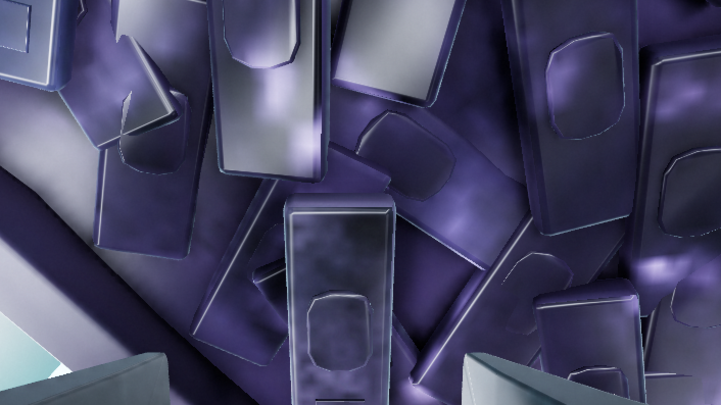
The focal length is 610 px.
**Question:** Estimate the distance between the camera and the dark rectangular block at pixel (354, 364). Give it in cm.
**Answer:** 9.6 centimeters

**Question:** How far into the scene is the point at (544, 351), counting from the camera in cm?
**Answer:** 10.4 centimeters

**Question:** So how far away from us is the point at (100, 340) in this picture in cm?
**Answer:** 9.8 centimeters

